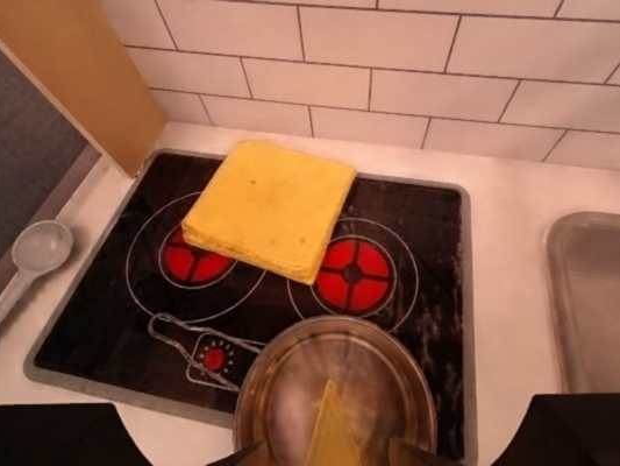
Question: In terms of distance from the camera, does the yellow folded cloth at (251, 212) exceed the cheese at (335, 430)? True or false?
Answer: True

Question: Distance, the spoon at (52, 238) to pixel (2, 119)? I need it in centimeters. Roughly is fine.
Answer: 14cm

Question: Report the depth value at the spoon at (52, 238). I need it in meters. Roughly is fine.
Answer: 0.25m

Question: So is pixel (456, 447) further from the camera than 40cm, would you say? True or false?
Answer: False

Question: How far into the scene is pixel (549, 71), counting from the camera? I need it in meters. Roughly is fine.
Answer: 0.19m

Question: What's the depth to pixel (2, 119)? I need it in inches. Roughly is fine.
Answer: 12in

